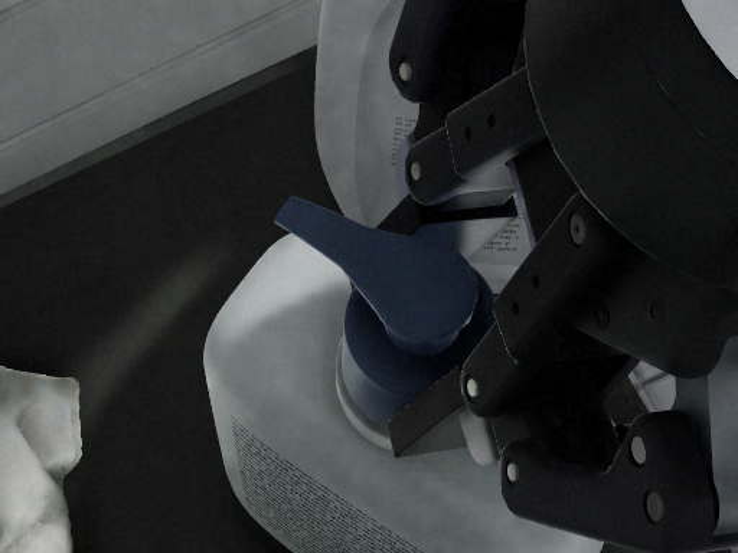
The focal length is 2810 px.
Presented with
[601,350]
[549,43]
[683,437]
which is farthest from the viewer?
[601,350]

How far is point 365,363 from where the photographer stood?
539 millimetres

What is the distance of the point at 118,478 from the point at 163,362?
0.034m

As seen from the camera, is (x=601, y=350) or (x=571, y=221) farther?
(x=601, y=350)

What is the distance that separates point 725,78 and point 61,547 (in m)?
0.356

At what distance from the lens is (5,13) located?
655mm

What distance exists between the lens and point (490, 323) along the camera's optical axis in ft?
1.777

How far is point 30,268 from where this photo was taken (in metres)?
0.746

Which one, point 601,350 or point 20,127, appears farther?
point 20,127

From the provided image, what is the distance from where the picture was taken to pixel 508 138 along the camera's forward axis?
483mm

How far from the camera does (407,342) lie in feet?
1.745

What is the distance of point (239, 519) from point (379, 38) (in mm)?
161

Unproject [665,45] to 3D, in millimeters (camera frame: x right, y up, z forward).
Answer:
(42, 33, 402)

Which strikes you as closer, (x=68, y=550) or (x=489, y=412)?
(x=489, y=412)

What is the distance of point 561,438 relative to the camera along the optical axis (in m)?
0.502

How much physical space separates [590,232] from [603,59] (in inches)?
2.03

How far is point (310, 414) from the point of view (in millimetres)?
580

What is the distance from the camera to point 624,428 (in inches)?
20.08

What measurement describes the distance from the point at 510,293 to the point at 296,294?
109 mm

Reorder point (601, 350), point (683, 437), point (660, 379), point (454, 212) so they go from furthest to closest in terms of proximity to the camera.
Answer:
point (660, 379) > point (454, 212) > point (601, 350) > point (683, 437)

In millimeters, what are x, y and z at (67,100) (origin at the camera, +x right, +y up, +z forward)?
(-77, 45, 717)

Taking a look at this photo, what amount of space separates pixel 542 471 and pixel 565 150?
3.19 inches

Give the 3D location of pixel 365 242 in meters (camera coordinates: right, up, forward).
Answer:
(-0.001, 0.006, 0.525)
